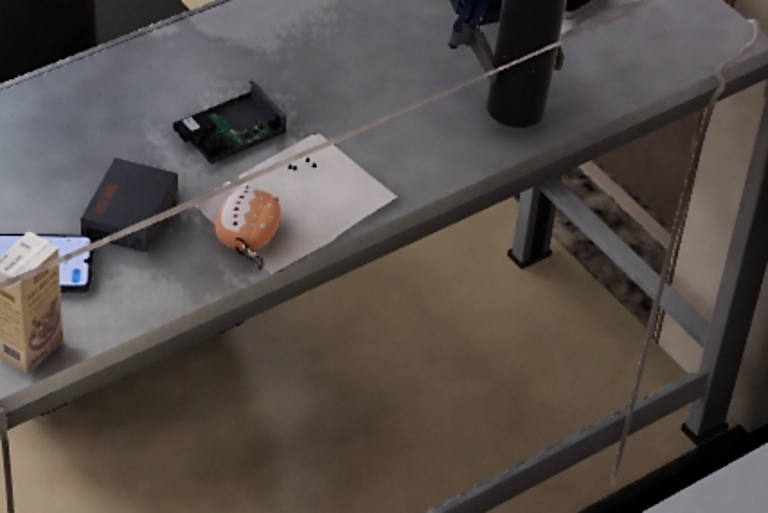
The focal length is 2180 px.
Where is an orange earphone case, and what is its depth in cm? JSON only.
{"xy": [238, 215], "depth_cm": 220.5}
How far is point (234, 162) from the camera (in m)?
2.310
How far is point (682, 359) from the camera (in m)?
3.049
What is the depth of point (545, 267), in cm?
319.2
